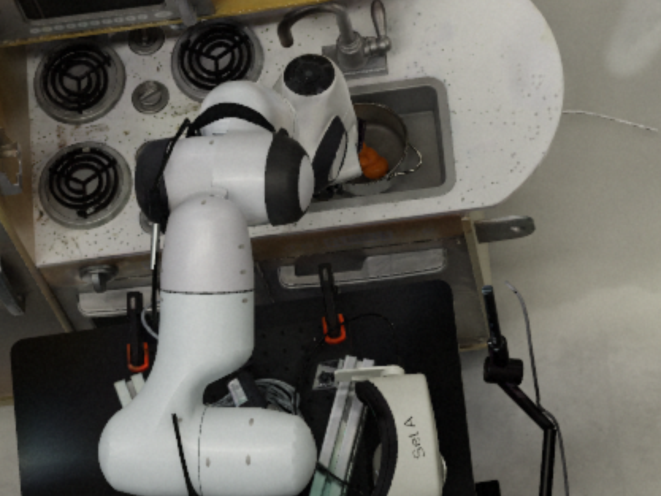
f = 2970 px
The depth of the tap lever @ column 385, row 46 is 421 cm.
Taking depth into account, the tap spout @ column 314, row 8 and the white vr headset @ column 384, row 387 are 61 cm apart.
The distance from the tap lever @ column 385, row 46 to the point at column 241, row 160 is 76 cm.
With the point at column 184, row 149 set to zero depth, the tap spout @ column 314, row 8 sits at 56 cm.
In the real scene, the point at column 94, row 260 and the microwave door @ column 15, row 11 are separated by 41 cm, point to point.
